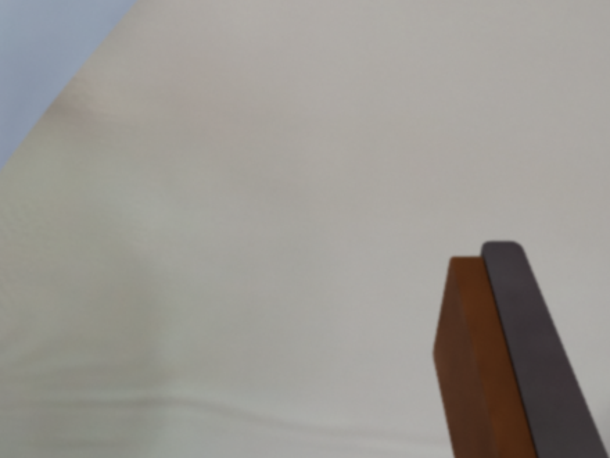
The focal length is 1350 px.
distance from camera to the point at (x=13, y=367)? [cm]
=> I'd say 40.8 centimetres.
Could you estimate how far the point at (x=70, y=394) is from the camera? [cm]
=> That's 41.5 centimetres.
Is it the case that the point at (x=424, y=404) lies farther from the camera than the point at (x=198, y=32)? Reply YES or NO.
=> YES.
Camera distance of the point at (x=412, y=197)? [cm]
=> I'd estimate 40.2 centimetres.
How far is the point at (x=90, y=269) from me, looking through this camera? [cm]
=> Depth: 39.8 centimetres.
Check: the point at (x=228, y=67) nearer than 90 centimetres to camera? Reply YES or NO.
=> YES.
